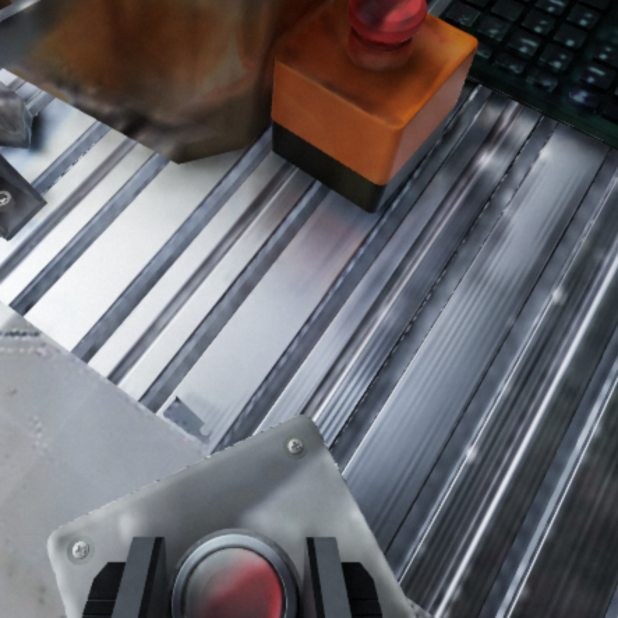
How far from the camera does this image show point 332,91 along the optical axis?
28.3cm

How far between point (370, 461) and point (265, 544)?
13.8 centimetres

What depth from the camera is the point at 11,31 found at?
0.181 m

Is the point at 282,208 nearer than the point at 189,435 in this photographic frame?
No

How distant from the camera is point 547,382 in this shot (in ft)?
1.022

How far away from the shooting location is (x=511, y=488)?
0.942ft

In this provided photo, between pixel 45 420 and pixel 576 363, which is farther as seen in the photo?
pixel 576 363

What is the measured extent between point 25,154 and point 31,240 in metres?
0.054

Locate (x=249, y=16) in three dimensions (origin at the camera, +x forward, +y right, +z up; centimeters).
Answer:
(26.4, -2.5, 12.1)

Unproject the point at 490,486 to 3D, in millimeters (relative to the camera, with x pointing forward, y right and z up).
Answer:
(288, 75, -74)

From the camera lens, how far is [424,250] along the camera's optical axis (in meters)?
0.333

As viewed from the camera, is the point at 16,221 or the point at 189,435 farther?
the point at 16,221

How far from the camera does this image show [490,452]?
11.52 inches

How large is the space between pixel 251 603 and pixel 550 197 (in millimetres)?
276

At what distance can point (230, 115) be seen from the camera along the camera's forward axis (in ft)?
1.045

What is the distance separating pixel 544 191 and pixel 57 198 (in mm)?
254

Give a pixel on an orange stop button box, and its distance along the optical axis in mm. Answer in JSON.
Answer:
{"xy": [377, 87], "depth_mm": 286}

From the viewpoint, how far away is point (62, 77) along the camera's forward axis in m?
0.214
